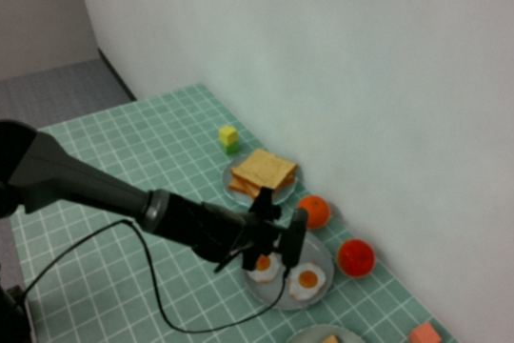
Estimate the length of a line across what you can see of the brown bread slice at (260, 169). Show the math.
True span ≈ 11.3 cm
Edge pixels: (242, 162), (285, 180)
Span in pixels = √((285 - 242)² + (180 - 162)²) = 47 px
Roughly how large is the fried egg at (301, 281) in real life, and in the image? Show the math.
True span ≈ 6.9 cm
Edge pixels: (289, 281), (325, 281)
Span in pixels = 325 - 289 = 36 px
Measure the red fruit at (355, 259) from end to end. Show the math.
True span ≈ 7.4 cm
Edge pixels: (355, 238), (355, 277)
Span in pixels = 277 - 238 = 39 px
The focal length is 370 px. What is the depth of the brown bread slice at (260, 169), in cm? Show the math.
Depth = focal length × true span / span in pixels = 370 × 11.3 / 47 = 89.0 cm
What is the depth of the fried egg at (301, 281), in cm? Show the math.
Depth = focal length × true span / span in pixels = 370 × 6.9 / 36 = 70.9 cm
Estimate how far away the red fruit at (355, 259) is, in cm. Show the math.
Depth = focal length × true span / span in pixels = 370 × 7.4 / 39 = 70.2 cm
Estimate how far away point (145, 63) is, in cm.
178.8
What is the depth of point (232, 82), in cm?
104.9
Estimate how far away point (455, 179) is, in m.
0.542
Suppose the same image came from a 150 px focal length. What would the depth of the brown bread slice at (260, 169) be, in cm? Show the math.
Depth = focal length × true span / span in pixels = 150 × 11.3 / 47 = 36.1 cm
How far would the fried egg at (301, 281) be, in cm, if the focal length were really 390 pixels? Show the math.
Depth = focal length × true span / span in pixels = 390 × 6.9 / 36 = 74.8 cm
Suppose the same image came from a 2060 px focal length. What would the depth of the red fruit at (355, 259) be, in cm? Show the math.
Depth = focal length × true span / span in pixels = 2060 × 7.4 / 39 = 390.9 cm
